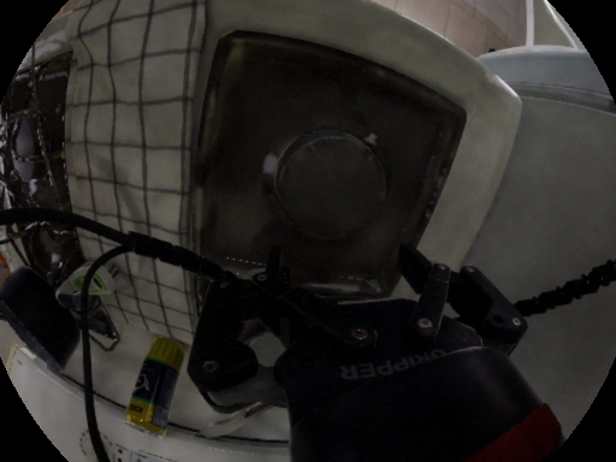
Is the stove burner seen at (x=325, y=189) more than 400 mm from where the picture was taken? No
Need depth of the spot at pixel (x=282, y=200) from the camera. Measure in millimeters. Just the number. 176
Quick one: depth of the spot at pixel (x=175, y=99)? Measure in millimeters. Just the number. 130
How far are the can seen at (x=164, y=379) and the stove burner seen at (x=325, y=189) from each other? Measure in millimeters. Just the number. 299
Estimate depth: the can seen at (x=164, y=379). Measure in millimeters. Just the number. 209
